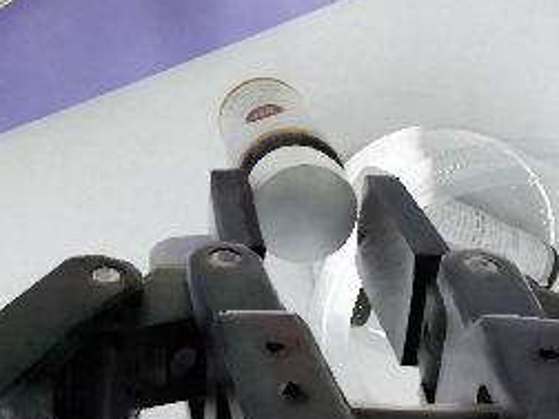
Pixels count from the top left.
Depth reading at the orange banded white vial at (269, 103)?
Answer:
That's 20.2 cm.
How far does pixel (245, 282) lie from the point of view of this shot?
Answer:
I'd estimate 12.1 cm.
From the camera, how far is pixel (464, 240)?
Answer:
Maybe 31.4 cm.
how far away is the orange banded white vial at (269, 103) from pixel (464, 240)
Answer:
Just about 13.5 cm.
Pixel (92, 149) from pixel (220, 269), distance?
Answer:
approx 19.8 cm
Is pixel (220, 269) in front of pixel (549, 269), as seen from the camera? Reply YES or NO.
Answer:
YES
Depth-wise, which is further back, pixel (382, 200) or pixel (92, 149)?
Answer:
Pixel (92, 149) is further.
